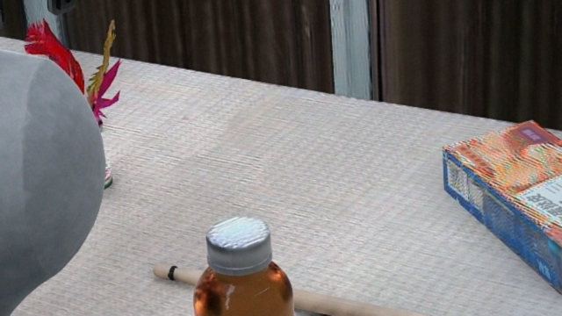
<question>Estimate the distance from the camera to the surface at (84, 178).</question>
<answer>The surface at (84, 178) sits about 58.2 centimetres away.</answer>
<question>Depth to the surface at (315, 304), please.</question>
<answer>Maybe 108.1 centimetres.</answer>
<question>Which of the surface at (324, 226) and the surface at (50, 254) is at the front, depth-wise?</question>
<answer>The surface at (50, 254) is the nearer one.</answer>
<question>Work out how far the surface at (145, 198) is from the camera's viewpoint.</question>
<answer>It's roughly 126.3 centimetres from the lens.</answer>
<question>How far is the surface at (124, 118) from where the picture was taken?</question>
<answer>Somewhere near 141.5 centimetres.</answer>
<question>Check whether the distance from the camera to the surface at (214, 280) is below 200 centimetres. Reply YES or NO.</question>
<answer>YES</answer>
